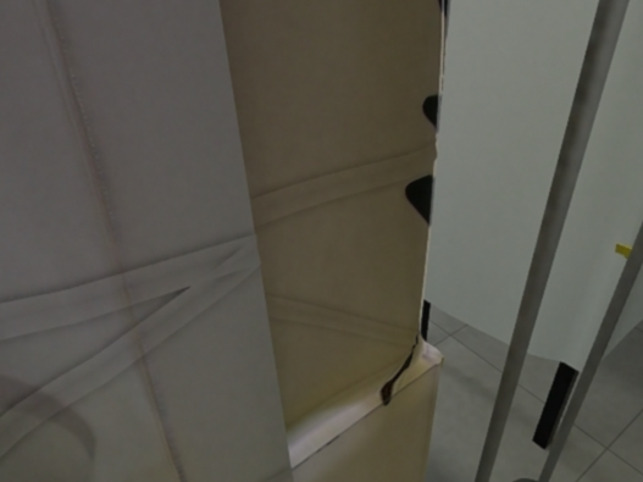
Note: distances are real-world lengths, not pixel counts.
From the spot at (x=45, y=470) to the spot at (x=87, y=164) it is 23.7 centimetres.
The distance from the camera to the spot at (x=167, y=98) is 23.6 centimetres.
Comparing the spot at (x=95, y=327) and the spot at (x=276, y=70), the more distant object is the spot at (x=276, y=70).
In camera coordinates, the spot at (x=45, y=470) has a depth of 31.3 centimetres.
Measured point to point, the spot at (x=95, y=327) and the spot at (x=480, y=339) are 161.4 centimetres apart.
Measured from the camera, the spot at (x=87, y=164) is 23.2 centimetres away.
